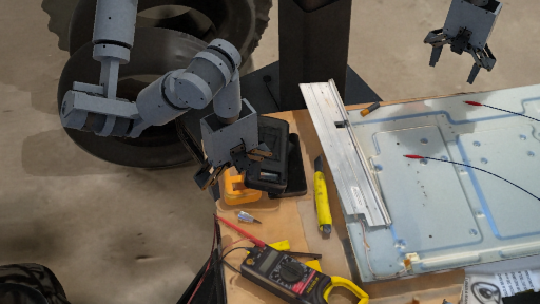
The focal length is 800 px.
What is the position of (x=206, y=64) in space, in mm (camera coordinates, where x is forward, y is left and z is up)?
(1209, 96, 131)

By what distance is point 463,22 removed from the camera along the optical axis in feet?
5.212

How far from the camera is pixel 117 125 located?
1.434 m

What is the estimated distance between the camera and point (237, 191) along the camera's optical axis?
165.5 cm

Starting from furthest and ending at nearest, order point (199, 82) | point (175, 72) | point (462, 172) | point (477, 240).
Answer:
point (462, 172)
point (477, 240)
point (175, 72)
point (199, 82)

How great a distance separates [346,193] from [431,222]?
0.584 feet

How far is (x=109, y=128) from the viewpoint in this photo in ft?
4.679

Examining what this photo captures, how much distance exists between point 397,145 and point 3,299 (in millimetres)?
1031

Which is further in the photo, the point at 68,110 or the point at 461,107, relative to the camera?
the point at 461,107

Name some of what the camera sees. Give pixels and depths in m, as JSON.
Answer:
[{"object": "pale blue-grey metal panel", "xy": [446, 214], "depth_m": 1.604}, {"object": "long silver metal strip", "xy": [354, 190], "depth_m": 1.628}, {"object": "clamp multimeter", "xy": [275, 263], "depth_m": 1.538}, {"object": "yellow utility knife", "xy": [326, 224], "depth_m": 1.613}]

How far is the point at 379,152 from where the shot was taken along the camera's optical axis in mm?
1706

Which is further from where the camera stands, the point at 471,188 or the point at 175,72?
the point at 471,188

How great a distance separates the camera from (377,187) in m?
1.639

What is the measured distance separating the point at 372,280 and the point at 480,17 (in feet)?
1.800

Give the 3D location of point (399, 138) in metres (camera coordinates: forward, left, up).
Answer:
(1.728, -0.278, 0.028)

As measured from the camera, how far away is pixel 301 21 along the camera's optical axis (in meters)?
1.933

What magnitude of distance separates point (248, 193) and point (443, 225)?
39.8cm

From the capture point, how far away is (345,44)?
205.0 cm
